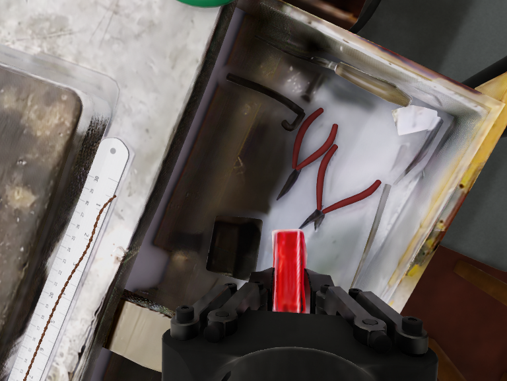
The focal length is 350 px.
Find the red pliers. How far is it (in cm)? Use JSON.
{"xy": [325, 147], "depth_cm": 46.9}
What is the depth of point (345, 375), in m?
0.09
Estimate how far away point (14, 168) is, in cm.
24.7
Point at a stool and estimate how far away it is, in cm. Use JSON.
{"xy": [491, 282], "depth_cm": 86.4}
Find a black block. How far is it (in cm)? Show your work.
Position in the image: (236, 263)
Opposite edges: (229, 276), (238, 217)
Span in pixels = √((238 − 229)² + (276 − 217)²) = 60 px
True span ≈ 8.2 cm
Depth = focal length × true span ÷ span in pixels = 350 × 8.2 ÷ 60 = 47.8 cm
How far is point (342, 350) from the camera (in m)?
0.12
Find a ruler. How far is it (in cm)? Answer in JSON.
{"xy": [107, 167], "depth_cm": 26.5}
